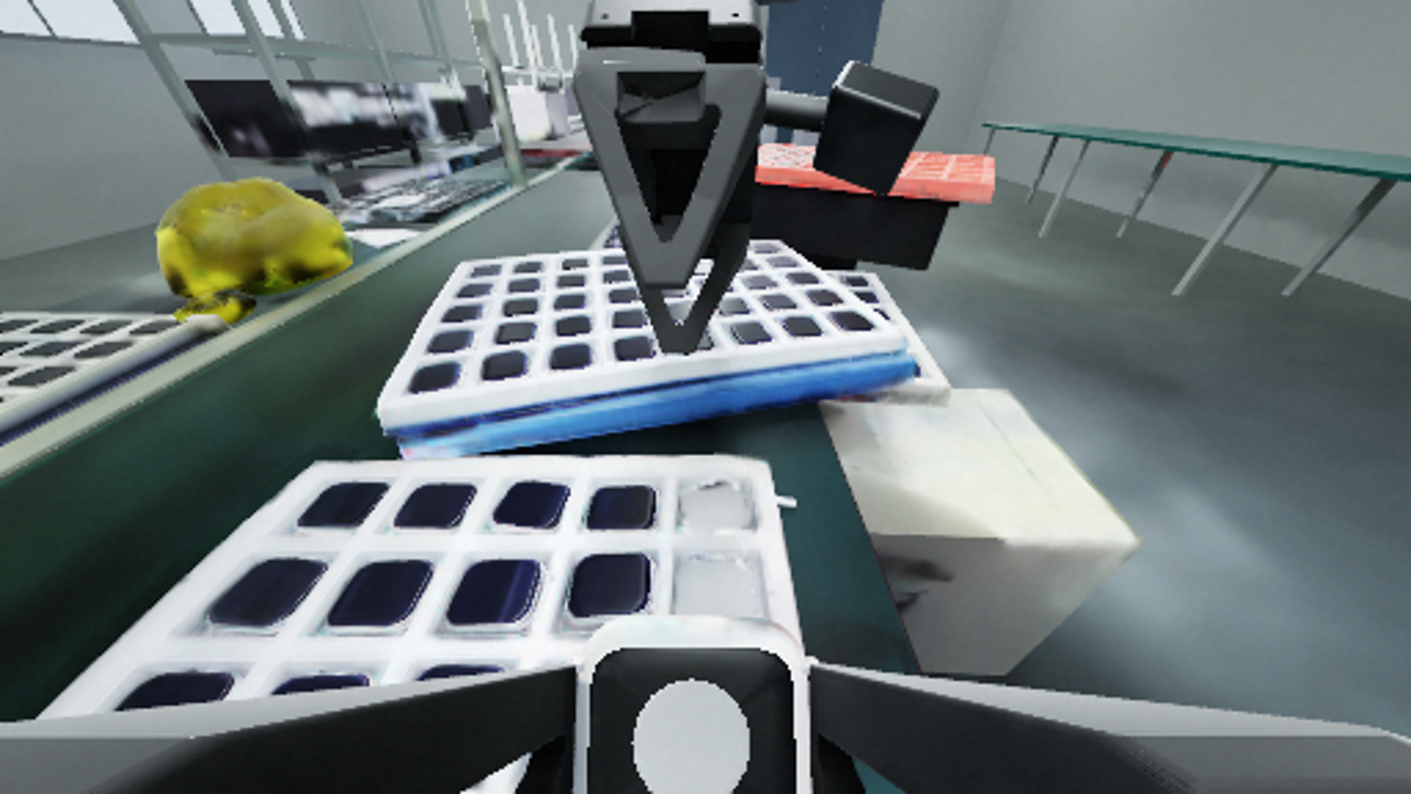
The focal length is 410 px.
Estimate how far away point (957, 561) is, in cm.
64.9
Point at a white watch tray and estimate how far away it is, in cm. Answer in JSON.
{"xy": [717, 563], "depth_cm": 24.8}
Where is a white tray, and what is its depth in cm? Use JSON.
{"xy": [425, 414], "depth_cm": 32.5}
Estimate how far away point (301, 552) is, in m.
0.237
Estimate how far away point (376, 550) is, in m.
0.239
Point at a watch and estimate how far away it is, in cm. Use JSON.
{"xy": [276, 585], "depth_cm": 21.9}
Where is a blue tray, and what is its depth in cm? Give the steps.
Pixel: (786, 387)
Edges: (399, 447), (917, 369)
Span in pixels = sqrt((917 - 399)**2 + (447 - 369)**2) = 524 px
Physical span ~ 46.8 cm
Distance = focal length * physical span / span in pixels = 410 * 46.8 / 524 = 36.6 cm
